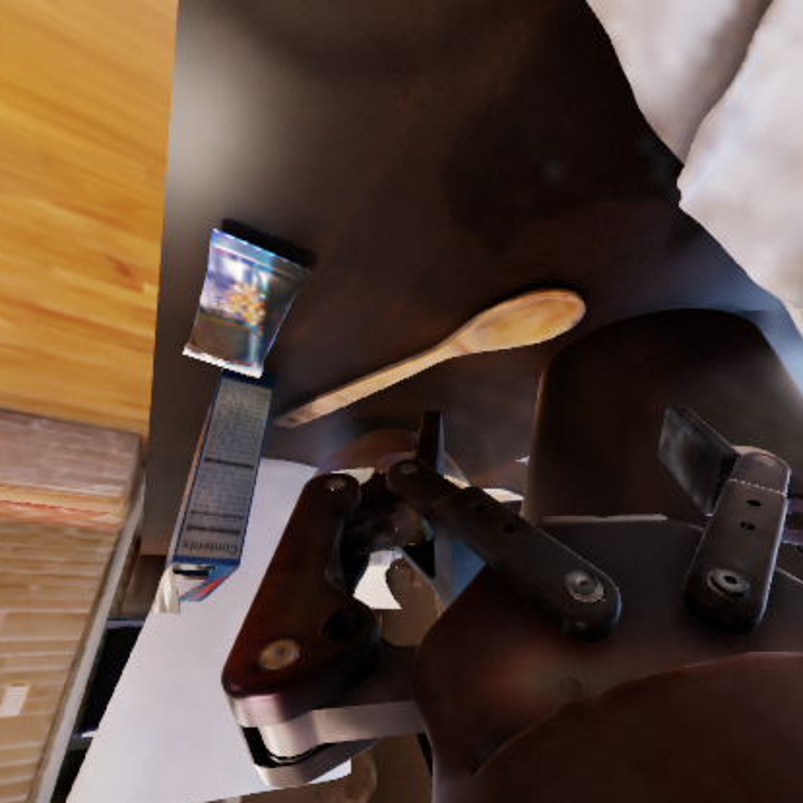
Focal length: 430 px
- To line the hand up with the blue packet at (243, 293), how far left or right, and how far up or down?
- 5.9 in left, 1.3 in up.
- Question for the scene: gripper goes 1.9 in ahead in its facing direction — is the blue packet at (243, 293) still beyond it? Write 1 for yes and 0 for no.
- 1
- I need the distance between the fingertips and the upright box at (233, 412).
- 9.6 in.
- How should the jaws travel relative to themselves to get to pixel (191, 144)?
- 5.7 in left, 3.9 in up, 2.2 in forward.
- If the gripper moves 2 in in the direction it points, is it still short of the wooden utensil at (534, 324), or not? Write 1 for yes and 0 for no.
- 1
